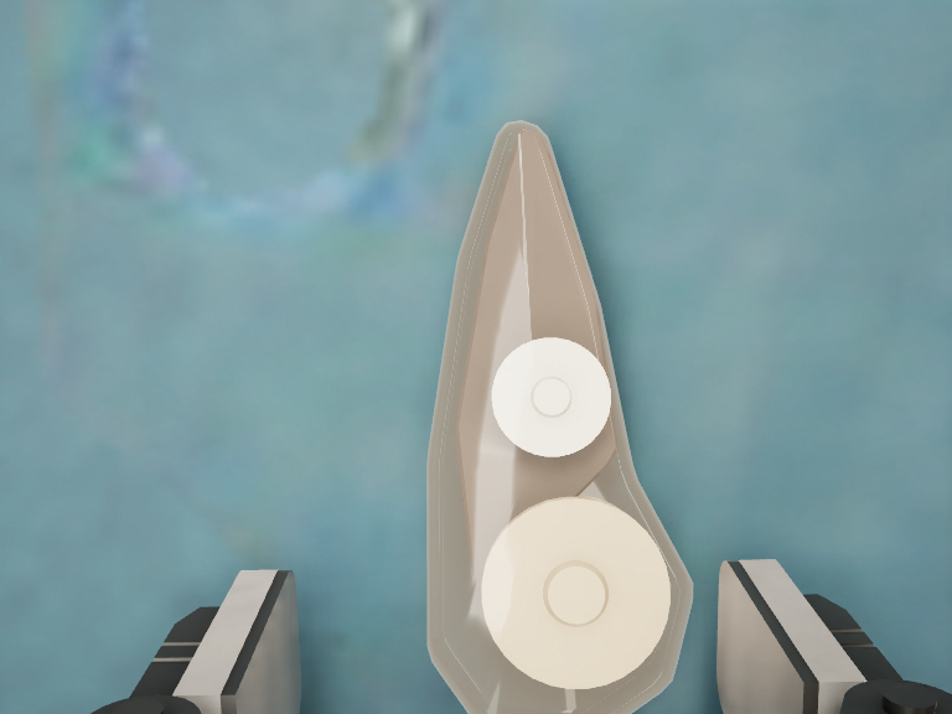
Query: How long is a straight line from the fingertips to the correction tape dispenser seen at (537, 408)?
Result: Approx. 1.3 in.
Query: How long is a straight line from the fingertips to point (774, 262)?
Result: Approx. 2.9 in.
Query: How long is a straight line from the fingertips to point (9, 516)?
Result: Approx. 3.3 in.
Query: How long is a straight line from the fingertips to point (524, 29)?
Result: Approx. 3.7 in.
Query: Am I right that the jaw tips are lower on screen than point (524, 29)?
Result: Yes.
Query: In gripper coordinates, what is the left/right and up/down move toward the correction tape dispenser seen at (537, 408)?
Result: 0.2 in right, 1.1 in up.
